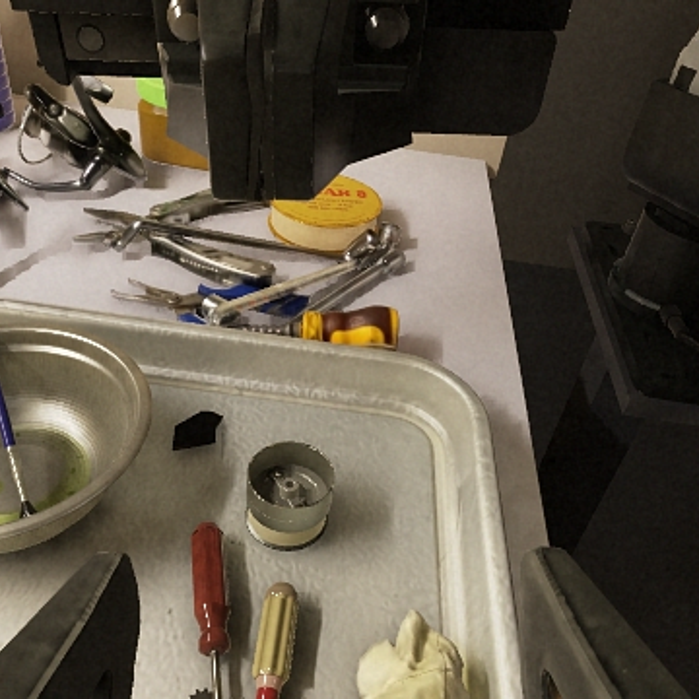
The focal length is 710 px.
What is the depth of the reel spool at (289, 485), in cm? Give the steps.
Physical span ≈ 5.0 cm
Edge pixels: (287, 551), (292, 441)
Span in the image = √((292 - 287)² + (551 - 441)²) = 110 px
Depth = focal length × physical span / span in the image = 710 × 5.0 / 110 = 32.3 cm
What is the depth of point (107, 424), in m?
0.357
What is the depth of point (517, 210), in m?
1.923
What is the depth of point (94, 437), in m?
0.359
